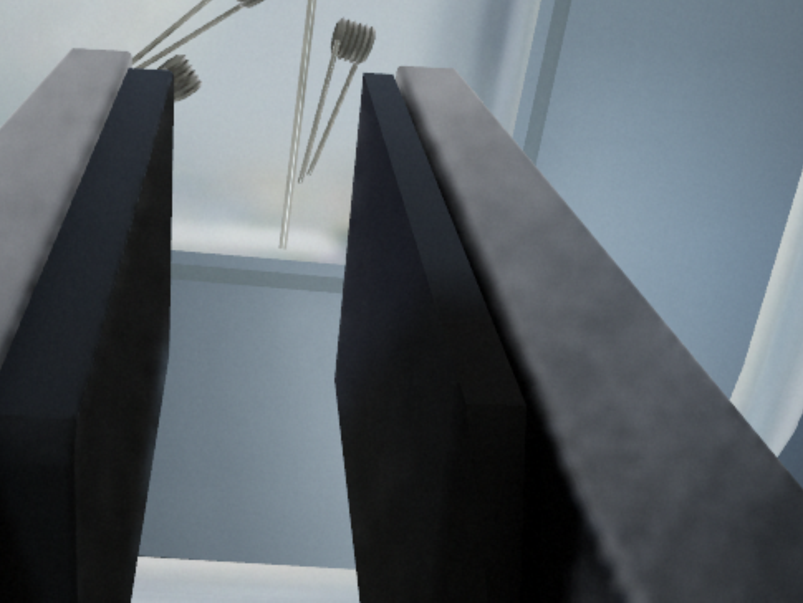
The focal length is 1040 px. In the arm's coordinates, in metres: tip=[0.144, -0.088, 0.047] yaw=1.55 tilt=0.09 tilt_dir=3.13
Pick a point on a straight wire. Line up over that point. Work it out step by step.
Straight wire: at (288, 201)
Going straight down, the gripper lands at: (257, 102)
Gap right in the picture ≈ 0.004 m
Gap up in the picture ≈ -0.010 m
Picture right, in the arm's axes = (cos(yaw), sin(yaw)) = (cos(1.55), sin(1.55)) = (0.021, 1.000)
Picture up, in the arm's axes = (-sin(yaw), cos(yaw)) = (-1.000, 0.021)
Move = gap right * picture right + gap up * picture up = 0.004 * (0.021, 1.000) + (-0.010) * (-1.000, 0.021) = (0.010, 0.004) m
Goal = tip + move = (0.144, -0.088) + (0.010, 0.004) = (0.154, -0.084) m
Distance to move = sqrt(0.010^2 + 0.004^2) = 0.011 m
Lined up before moving (within 0.02 m)? 0.011 < 0.02, so yes
